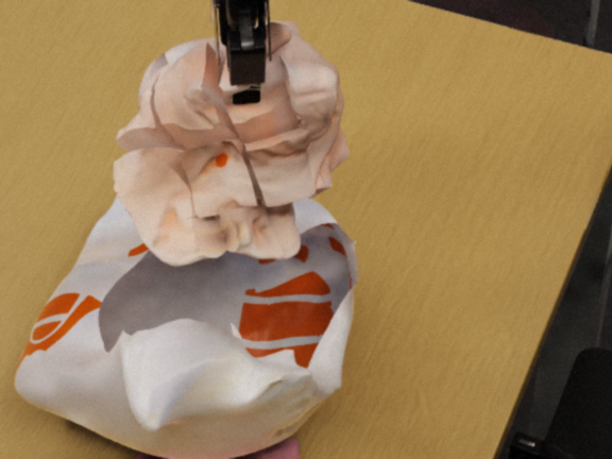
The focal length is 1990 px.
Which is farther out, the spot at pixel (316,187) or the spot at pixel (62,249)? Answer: spot at pixel (62,249)
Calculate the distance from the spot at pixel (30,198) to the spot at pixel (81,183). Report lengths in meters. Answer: 0.05
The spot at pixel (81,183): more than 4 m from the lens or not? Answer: No
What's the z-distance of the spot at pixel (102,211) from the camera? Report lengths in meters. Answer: 2.01
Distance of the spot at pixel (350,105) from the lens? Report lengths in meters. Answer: 2.11
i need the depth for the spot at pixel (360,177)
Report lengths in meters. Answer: 2.04
